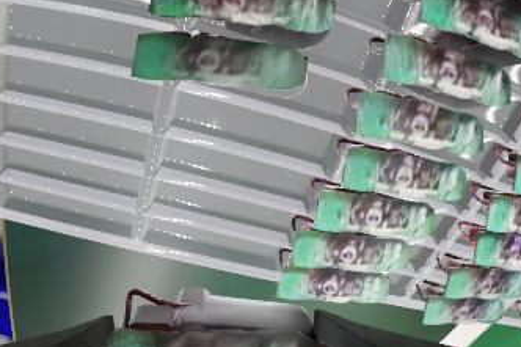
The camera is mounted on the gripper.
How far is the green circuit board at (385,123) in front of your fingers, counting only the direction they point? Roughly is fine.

2 inches

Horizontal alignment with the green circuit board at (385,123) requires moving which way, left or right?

right

